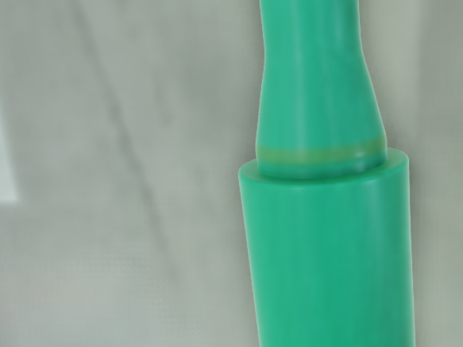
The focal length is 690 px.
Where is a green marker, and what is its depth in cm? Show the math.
Location: (354, 233)
Edge pixels: (250, 269), (411, 263)
Size in pixels = √((411 - 250)² + (269 - 263)²) = 161 px
Actual size ≈ 1.4 cm
Distance = focal length · actual size / size in pixels = 690 · 1.4 / 161 = 6.0 cm
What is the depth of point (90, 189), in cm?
9.0
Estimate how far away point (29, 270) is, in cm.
9.4
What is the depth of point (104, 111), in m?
0.087
